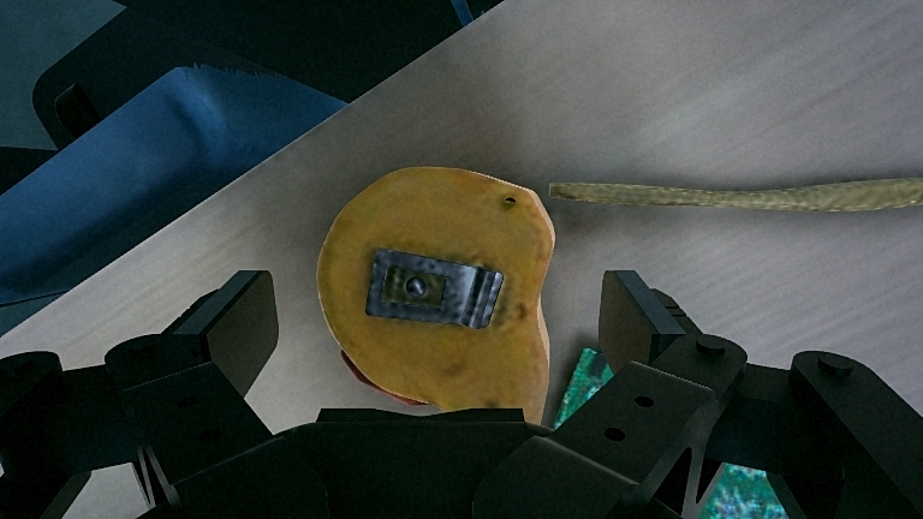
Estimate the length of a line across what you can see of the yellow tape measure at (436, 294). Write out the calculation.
Actual size: about 6.6 cm
Edges: (421, 405), (455, 168)
Apparent size = sqrt((455 - 421)^2 + (405 - 168)^2) = 239 px
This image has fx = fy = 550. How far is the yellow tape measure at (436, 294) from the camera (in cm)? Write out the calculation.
Depth = focal length * actual size / apparent size = 550 * 6.6 / 239 = 15.2 cm
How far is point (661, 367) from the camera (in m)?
0.091
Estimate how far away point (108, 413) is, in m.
0.093
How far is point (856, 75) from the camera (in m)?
0.158
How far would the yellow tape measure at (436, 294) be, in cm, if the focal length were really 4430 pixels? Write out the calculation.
Depth = focal length * actual size / apparent size = 4430 * 6.6 / 239 = 122.3 cm
